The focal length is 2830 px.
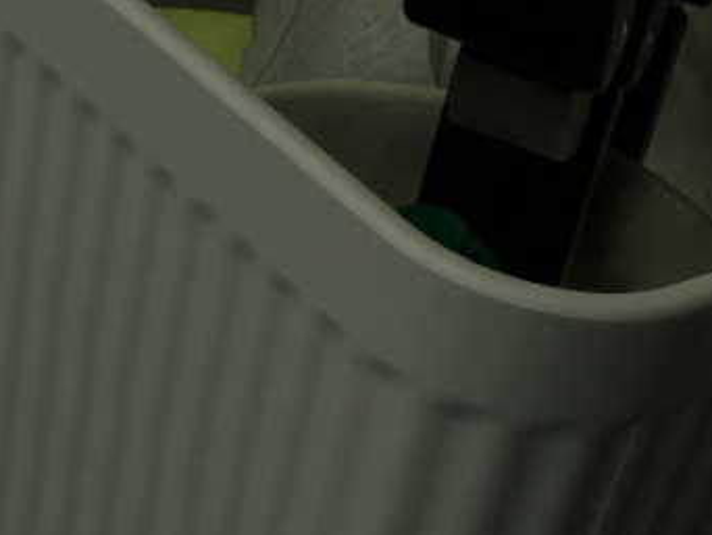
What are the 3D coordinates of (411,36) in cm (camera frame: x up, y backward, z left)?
(3.7, -45.8, -0.9)

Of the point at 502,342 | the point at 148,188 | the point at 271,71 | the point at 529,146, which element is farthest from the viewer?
the point at 271,71

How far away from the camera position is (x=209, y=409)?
28.8 centimetres

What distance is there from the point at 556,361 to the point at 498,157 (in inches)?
4.82

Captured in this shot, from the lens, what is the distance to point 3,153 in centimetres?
30.7

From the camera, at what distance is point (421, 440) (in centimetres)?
26.2

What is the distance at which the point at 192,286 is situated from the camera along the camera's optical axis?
284 millimetres

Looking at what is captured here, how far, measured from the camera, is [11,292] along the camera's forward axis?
313 millimetres

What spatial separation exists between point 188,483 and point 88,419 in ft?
0.064

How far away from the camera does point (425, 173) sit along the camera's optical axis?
37.8 cm

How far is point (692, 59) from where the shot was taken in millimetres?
448

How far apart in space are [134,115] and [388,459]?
0.045 metres

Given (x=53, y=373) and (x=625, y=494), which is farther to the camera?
(x=53, y=373)

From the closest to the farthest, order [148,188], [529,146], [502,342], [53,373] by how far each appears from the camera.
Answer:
[502,342] → [148,188] → [53,373] → [529,146]

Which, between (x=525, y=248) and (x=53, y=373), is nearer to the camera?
(x=53, y=373)

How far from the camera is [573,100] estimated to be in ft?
1.160

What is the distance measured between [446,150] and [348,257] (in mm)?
118

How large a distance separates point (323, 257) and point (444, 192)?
116 mm

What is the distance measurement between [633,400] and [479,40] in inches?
3.60

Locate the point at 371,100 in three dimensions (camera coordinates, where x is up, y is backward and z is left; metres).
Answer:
(0.023, -0.384, -0.002)

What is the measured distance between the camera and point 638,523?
27.6cm

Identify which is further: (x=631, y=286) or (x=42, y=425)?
(x=631, y=286)

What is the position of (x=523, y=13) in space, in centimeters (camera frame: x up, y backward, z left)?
(3.0, -33.3, -2.0)
